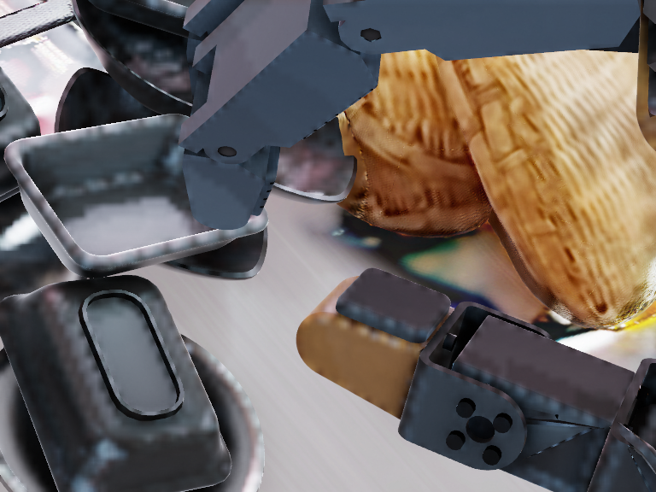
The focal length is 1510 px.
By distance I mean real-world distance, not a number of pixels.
the spot at pixel x=179, y=155 / the spot at pixel x=594, y=440 distance: 35 centimetres
distant one of the spot at pixel x=641, y=29, the spot at pixel x=179, y=155: The spot at pixel x=179, y=155
point-to-point distance the spot at pixel x=495, y=32–the spot at pixel x=641, y=29: 4 centimetres
